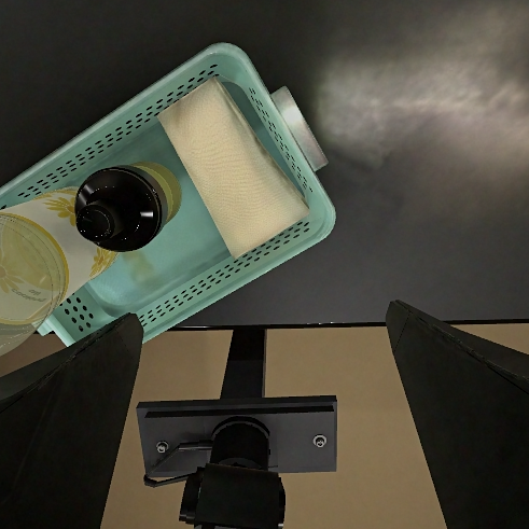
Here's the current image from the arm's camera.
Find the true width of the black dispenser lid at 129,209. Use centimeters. 6.7 cm
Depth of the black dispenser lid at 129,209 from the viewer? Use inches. 12.4 in
